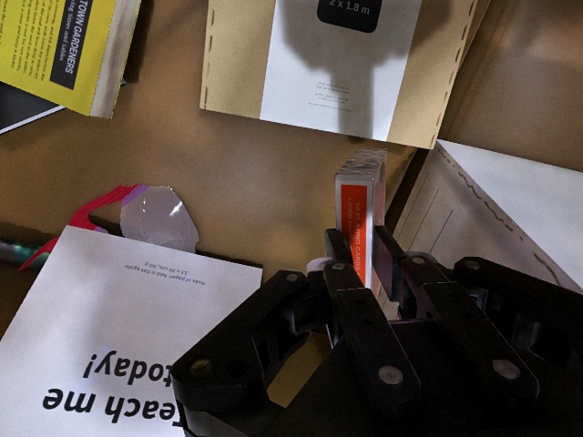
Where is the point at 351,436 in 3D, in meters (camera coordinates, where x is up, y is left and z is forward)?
(-0.044, -0.012, 0.067)

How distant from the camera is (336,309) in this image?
0.341 ft

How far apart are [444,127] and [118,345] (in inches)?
16.81

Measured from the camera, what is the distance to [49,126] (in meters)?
0.343

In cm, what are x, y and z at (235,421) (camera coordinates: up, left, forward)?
(-4.8, 1.3, 7.9)

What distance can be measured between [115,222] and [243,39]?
25.5 cm

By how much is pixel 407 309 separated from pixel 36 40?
300 mm

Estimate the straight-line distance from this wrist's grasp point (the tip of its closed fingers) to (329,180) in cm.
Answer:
21.3

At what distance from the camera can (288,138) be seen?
34.9 centimetres

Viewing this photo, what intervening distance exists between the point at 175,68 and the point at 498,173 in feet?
1.021

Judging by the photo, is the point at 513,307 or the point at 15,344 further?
the point at 15,344

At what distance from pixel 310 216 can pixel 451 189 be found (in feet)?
0.505

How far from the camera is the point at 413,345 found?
0.090 m

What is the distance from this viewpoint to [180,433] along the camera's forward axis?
0.302 meters

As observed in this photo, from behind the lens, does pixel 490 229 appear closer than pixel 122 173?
Yes

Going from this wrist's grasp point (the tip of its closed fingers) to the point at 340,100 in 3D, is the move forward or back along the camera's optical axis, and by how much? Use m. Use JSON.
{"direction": "forward", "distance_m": 0.134}

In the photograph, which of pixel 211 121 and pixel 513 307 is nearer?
pixel 513 307

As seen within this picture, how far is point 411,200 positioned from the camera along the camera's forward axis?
15.53 inches

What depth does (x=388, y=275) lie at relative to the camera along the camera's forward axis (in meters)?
0.144

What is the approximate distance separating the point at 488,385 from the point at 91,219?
42.8 centimetres

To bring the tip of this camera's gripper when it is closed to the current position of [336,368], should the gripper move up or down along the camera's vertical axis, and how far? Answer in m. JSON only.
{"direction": "down", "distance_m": 0.025}

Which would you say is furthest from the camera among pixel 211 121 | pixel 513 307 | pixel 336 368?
pixel 211 121

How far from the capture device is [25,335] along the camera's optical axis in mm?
302

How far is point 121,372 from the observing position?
1.021ft

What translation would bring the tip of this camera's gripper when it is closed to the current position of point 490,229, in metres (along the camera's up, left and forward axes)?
(0.006, -0.104, 0.054)

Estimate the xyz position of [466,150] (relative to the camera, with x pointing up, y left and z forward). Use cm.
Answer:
(7.1, -18.5, 34.9)

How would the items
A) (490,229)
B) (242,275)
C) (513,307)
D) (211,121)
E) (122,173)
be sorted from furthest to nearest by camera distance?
1. (242,275)
2. (122,173)
3. (211,121)
4. (490,229)
5. (513,307)
